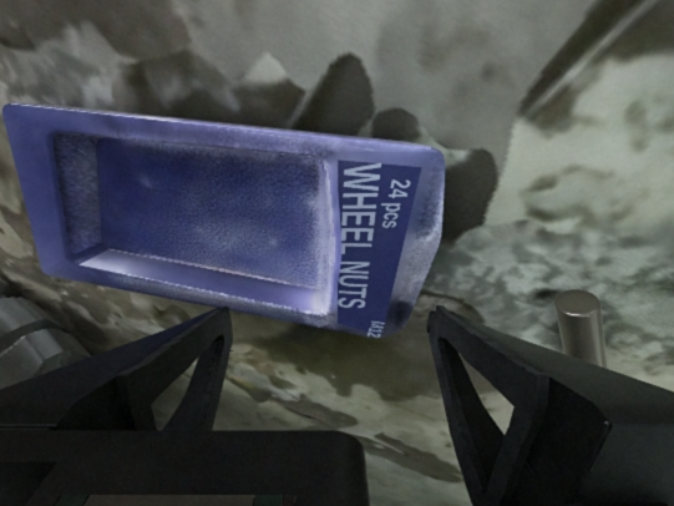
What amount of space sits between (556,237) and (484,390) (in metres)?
0.161

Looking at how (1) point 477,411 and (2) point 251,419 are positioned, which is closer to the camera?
(1) point 477,411

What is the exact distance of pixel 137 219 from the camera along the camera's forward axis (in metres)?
0.218

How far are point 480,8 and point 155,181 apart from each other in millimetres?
186

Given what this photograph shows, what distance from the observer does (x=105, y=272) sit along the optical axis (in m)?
0.238

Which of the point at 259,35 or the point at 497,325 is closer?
the point at 259,35

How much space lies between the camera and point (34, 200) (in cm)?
20.3

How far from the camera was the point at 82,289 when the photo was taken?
0.306m

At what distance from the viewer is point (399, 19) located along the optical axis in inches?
5.17

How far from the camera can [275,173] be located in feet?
0.577

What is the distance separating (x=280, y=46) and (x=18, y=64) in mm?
154

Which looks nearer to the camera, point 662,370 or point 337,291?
point 337,291

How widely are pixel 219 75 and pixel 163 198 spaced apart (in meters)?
0.086

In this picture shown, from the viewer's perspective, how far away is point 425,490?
0.455 metres

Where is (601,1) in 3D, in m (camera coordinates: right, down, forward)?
(0.095, -0.091, 0.118)

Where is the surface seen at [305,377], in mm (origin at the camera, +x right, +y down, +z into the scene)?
(-32, 121, 327)

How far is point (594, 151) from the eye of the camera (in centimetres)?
15.0

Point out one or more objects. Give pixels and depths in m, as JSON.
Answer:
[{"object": "blue-purple tray", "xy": [356, 263], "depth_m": 0.186}]
